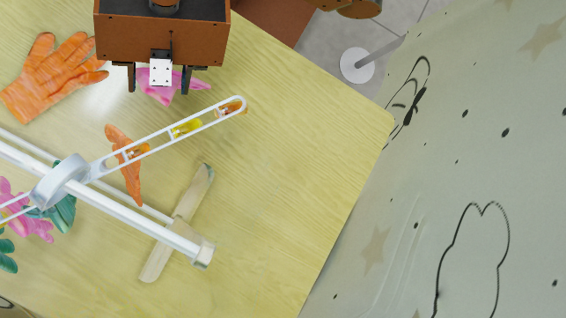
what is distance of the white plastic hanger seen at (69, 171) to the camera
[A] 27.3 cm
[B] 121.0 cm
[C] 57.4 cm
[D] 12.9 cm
C

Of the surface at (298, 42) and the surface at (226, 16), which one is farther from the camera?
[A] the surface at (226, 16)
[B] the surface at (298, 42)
B

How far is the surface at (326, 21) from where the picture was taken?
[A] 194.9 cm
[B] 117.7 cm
A

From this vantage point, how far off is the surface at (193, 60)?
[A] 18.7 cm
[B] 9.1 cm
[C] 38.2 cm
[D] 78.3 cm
D

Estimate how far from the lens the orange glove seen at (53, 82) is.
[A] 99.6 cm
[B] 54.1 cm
A

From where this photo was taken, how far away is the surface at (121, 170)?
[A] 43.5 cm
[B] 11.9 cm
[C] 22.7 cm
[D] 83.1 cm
D

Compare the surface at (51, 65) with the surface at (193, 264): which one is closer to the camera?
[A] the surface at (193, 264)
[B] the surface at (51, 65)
A

